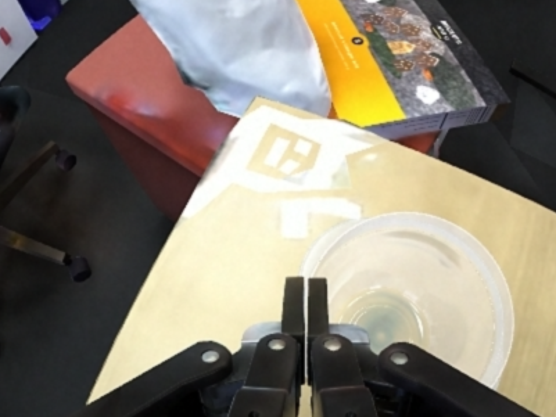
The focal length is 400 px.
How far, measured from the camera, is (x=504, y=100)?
1.550ft

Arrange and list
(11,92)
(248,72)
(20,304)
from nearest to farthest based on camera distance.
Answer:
(248,72), (11,92), (20,304)

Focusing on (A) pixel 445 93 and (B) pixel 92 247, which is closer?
(A) pixel 445 93

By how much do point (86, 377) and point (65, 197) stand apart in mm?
556

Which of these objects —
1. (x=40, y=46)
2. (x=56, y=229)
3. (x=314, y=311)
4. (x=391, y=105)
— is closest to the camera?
(x=314, y=311)

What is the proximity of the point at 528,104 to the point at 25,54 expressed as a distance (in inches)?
82.84

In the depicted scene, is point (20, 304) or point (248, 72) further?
point (20, 304)

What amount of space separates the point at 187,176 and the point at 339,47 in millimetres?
291

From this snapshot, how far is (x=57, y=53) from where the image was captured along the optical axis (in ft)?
4.85

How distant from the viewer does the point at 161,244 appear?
106.1 cm

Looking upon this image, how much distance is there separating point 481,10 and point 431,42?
132.7 cm

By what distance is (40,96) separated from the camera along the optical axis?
1368 mm

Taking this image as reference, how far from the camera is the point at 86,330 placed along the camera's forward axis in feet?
3.17

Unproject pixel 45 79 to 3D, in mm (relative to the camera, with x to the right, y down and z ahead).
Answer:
(-959, -540, 1410)

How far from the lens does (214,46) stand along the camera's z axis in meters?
0.38

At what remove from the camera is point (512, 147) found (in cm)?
114.5

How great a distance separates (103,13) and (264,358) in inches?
75.56

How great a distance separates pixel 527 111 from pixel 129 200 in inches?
53.49

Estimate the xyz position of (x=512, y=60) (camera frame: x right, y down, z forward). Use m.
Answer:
(0.909, -0.610, 1.328)

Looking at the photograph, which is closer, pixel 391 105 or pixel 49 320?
pixel 391 105

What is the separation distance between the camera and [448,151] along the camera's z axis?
1.14 meters

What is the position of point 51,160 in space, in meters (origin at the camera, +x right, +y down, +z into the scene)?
(-0.772, -0.176, 1.221)

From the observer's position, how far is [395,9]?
1.836 ft
